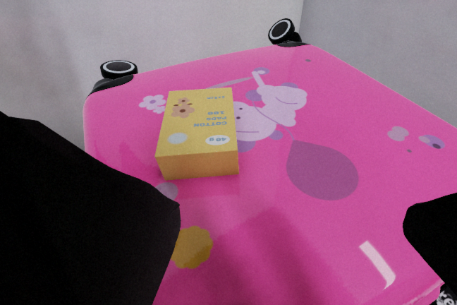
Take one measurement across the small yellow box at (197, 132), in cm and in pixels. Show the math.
Physical span ≈ 6.5 cm
Edge pixels: (158, 136), (236, 130)
Span in pixels = √((236 - 158)² + (136 - 130)²) = 78 px
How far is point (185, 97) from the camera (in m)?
0.243
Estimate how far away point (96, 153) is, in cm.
23.9
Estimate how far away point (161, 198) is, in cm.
7.6
